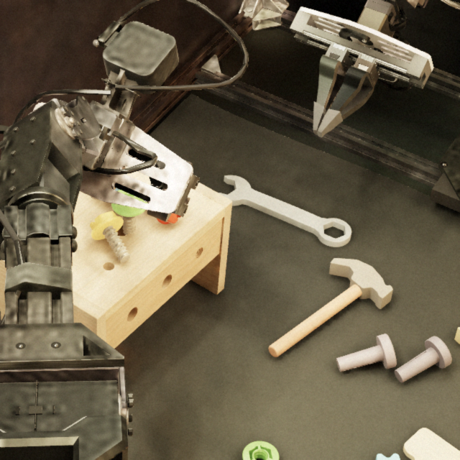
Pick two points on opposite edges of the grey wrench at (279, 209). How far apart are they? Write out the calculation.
Real span ≈ 14.4 cm
Edges: (234, 190), (349, 239)
Span in pixels = √((349 - 234)² + (239 - 190)²) = 125 px
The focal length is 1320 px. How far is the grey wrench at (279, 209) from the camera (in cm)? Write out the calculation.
Distance = focal length × real span / span in pixels = 1320 × 14.4 / 125 = 152.1 cm
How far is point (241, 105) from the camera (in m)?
1.61
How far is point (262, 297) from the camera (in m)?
1.39
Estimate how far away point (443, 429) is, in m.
1.28
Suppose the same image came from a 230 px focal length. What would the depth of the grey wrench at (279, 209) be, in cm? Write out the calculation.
Distance = focal length × real span / span in pixels = 230 × 14.4 / 125 = 26.5 cm
